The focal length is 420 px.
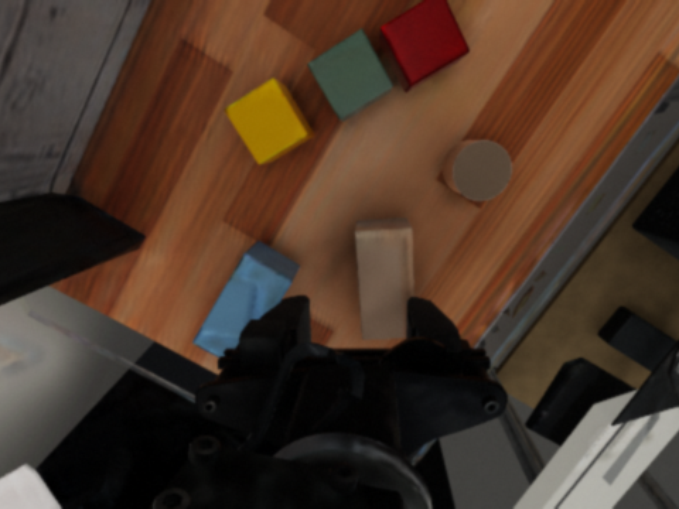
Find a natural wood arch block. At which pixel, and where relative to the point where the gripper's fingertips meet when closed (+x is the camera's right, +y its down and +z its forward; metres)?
(388,279), offset (0.016, -0.018, 0.018)

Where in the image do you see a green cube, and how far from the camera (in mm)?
(354, 71), 193 mm

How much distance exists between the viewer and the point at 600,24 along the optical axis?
0.674ft

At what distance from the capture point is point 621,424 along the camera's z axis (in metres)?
0.25

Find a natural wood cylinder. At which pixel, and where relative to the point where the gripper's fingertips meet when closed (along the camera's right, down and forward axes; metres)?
(490, 161), offset (0.063, -0.075, -0.002)

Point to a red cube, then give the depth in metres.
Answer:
(418,45), 0.188 metres

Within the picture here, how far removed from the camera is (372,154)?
0.757 ft

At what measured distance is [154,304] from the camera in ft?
0.86

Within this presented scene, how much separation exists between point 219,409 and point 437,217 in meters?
0.15

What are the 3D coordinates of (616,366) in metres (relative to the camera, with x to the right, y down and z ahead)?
(0.448, 0.182, 0.647)

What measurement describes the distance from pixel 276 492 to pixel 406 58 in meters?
0.18

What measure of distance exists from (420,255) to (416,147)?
6.1cm

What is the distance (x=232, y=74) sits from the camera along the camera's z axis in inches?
8.86

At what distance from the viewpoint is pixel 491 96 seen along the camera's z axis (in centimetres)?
21.8

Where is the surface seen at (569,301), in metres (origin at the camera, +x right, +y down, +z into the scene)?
(0.355, 0.073, 0.623)

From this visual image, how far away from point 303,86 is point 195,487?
7.82 inches

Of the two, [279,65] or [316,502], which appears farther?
[279,65]

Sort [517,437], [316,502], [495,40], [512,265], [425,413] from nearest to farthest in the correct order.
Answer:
[316,502] < [425,413] < [495,40] < [512,265] < [517,437]

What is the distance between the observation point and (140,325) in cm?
26.7

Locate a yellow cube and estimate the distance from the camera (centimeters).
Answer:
(277, 126), 20.2 centimeters

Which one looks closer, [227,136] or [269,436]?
[269,436]

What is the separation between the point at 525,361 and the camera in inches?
25.75
